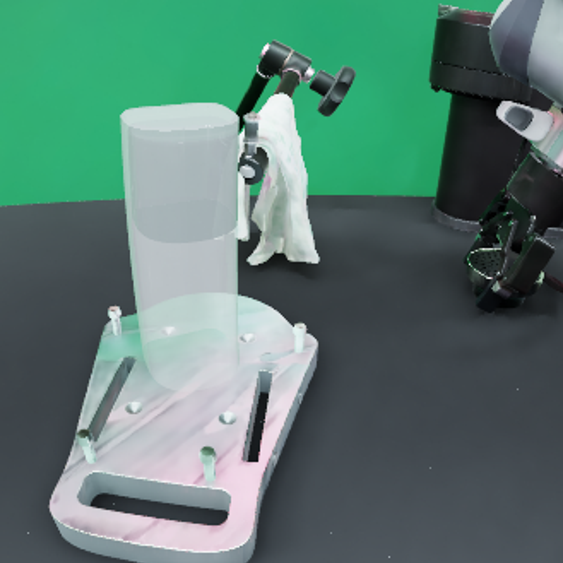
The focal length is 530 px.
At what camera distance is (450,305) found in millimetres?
553

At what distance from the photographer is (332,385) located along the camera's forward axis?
436 millimetres

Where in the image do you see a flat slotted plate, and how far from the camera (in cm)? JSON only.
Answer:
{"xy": [120, 430], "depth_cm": 35.1}

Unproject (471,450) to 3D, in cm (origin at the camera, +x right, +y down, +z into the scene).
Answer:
(14.0, 12.8, 36.8)

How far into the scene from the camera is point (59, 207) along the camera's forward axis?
764 millimetres

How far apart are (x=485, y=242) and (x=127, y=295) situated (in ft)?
1.339

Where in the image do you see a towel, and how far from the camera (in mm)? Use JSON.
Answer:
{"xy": [284, 170], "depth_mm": 515}

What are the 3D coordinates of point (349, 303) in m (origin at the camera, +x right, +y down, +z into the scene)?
(0.071, 0.023, 0.551)

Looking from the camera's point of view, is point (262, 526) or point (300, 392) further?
point (300, 392)

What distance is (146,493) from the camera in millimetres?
322

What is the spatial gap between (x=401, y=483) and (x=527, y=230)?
0.962 feet

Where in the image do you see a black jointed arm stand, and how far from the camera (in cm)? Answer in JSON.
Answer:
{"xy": [279, 57], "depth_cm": 60.6}

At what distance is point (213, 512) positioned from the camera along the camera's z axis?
32.1 centimetres

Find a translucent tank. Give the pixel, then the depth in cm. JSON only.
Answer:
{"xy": [189, 242], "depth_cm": 33.3}

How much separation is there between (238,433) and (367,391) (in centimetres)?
12.7

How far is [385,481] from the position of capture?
34.5 cm

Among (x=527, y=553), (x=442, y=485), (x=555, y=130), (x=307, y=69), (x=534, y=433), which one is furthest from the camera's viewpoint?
(x=307, y=69)

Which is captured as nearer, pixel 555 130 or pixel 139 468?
pixel 139 468

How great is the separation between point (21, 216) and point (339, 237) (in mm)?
470

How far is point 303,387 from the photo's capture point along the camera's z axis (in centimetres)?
41.6

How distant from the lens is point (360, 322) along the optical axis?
52.0 centimetres
